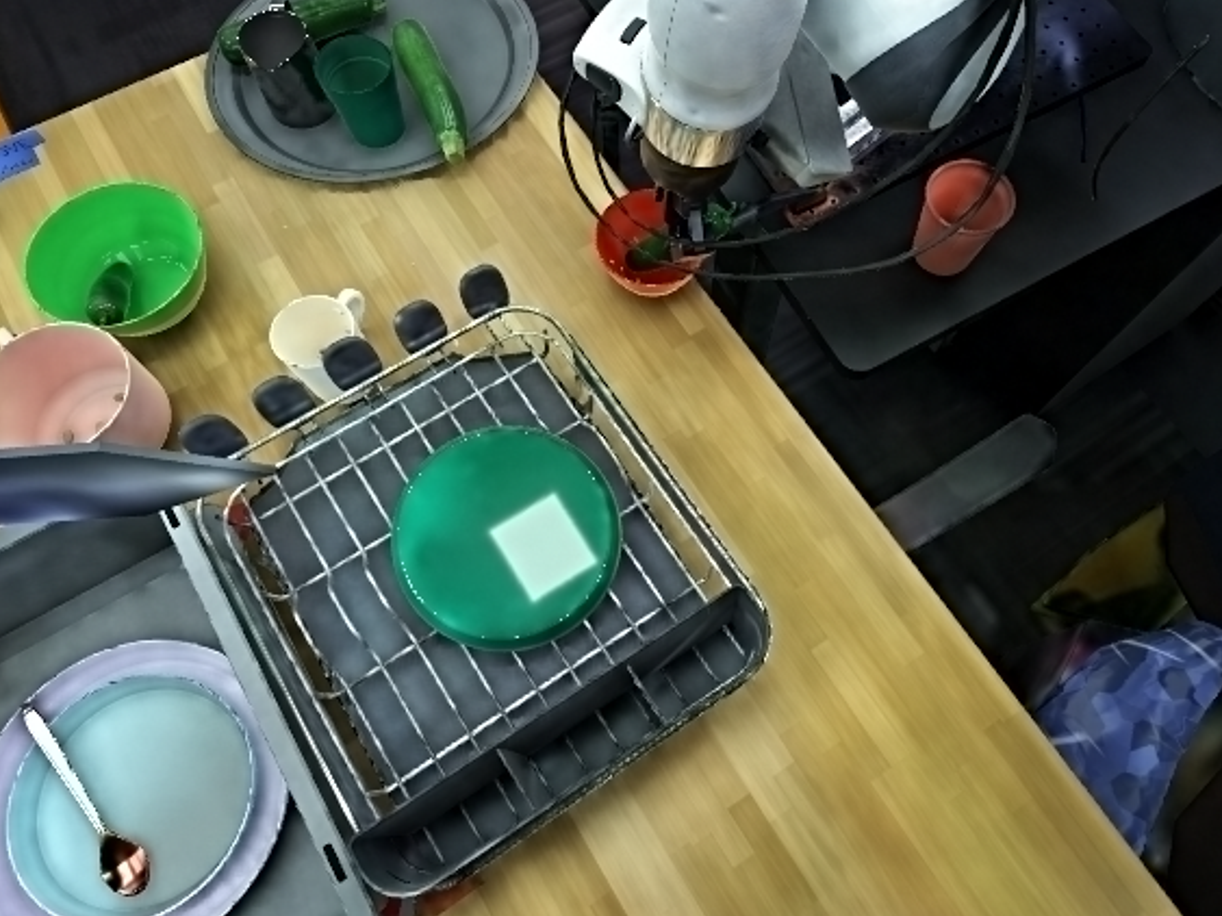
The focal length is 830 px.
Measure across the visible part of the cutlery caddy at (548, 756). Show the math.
Physical size: about 31.7 cm
Opposite edges: (364, 879), (763, 613)
Apparent size = sqrt((763 - 364)^2 + (879 - 613)^2) = 480 px
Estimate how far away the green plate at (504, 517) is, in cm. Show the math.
Physical size: about 17.9 cm
Opposite edges: (391, 538), (622, 538)
Apparent size = 622 - 391 = 231 px
Distance from the camera = focal length * physical size / apparent size = 830 * 17.9 / 231 = 64.3 cm
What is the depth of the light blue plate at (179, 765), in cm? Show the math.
Physical size: about 18.0 cm
Opposite edges: (51, 722), (209, 881)
Apparent size = sqrt((209 - 51)^2 + (881 - 722)^2) = 224 px
Distance from the camera = focal length * physical size / apparent size = 830 * 18.0 / 224 = 66.7 cm
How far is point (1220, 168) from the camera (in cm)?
84.3
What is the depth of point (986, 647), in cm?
143.6
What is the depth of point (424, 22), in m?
0.933
